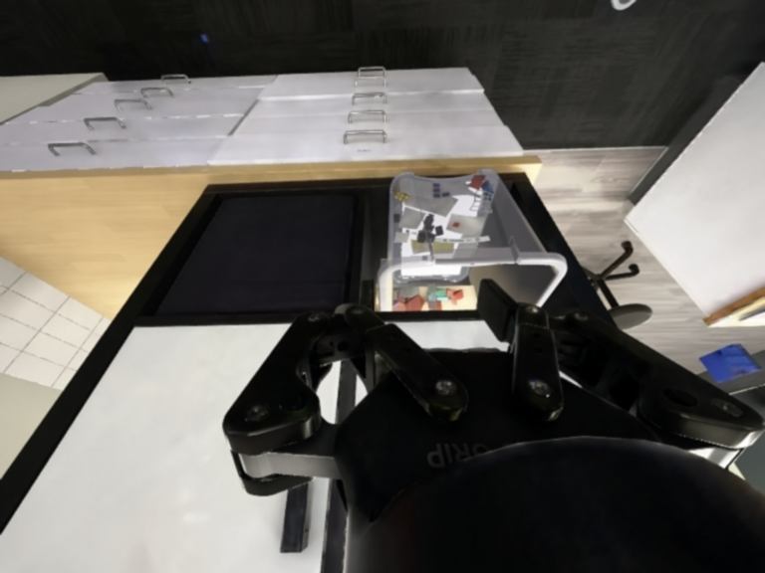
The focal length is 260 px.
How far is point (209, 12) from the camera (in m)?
1.026
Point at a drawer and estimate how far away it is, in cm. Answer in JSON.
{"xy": [476, 101], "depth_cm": 85.3}
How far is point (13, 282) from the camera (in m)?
0.879
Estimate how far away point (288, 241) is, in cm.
53.1
